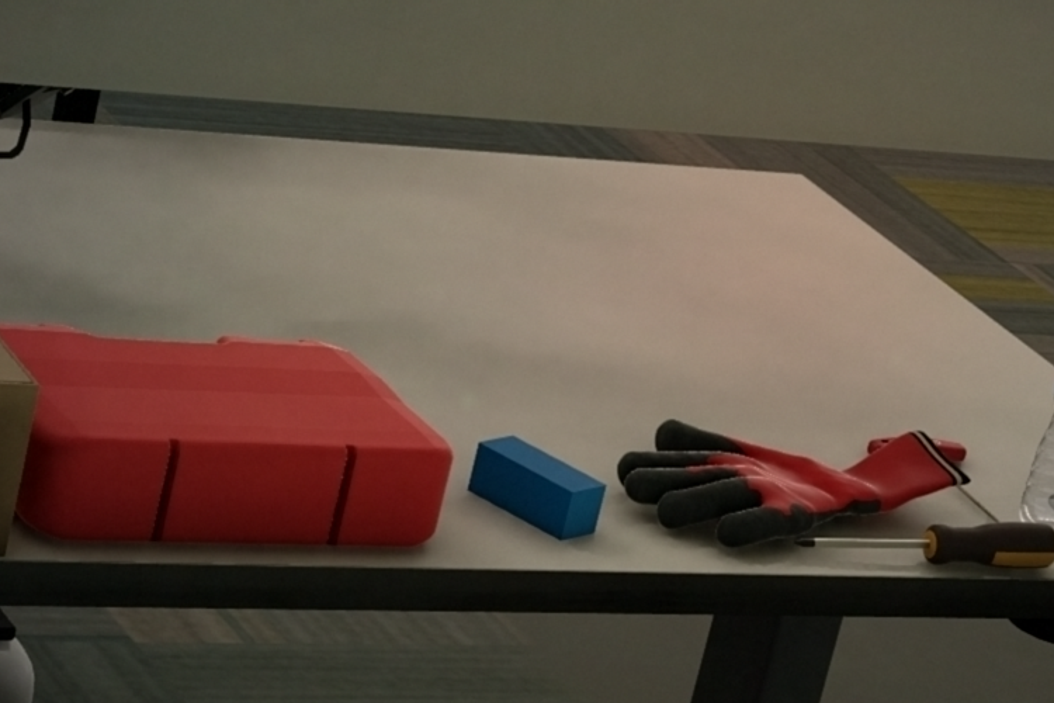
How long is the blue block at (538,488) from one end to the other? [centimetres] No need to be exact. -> Around 9 centimetres, longest side.
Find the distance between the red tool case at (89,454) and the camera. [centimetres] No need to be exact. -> Roughly 277 centimetres.
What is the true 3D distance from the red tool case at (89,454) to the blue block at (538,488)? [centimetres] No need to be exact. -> That's roughly 35 centimetres.
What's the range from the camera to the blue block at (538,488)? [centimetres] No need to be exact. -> It's 300 centimetres away.
